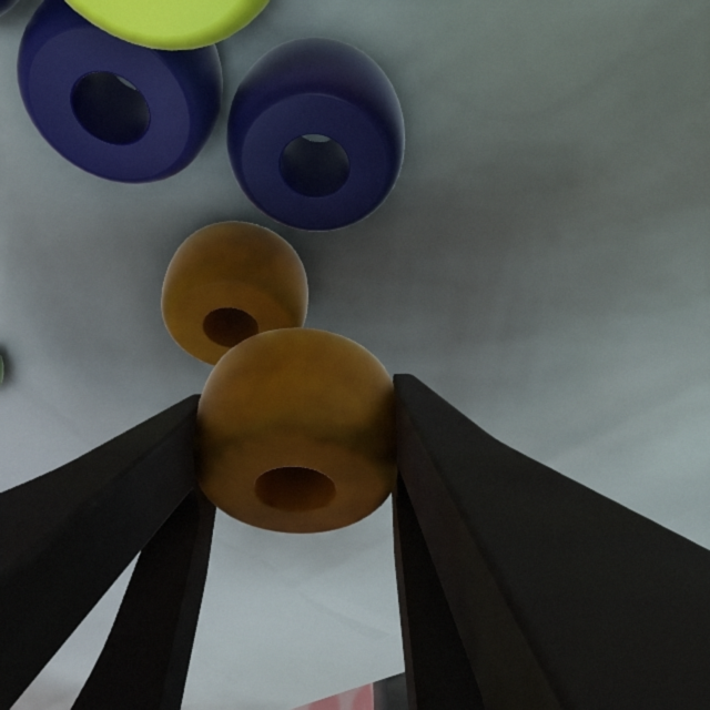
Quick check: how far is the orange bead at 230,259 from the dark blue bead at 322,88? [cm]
3.7
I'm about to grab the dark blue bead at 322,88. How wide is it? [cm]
2.7
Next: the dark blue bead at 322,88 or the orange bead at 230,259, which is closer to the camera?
dark blue bead
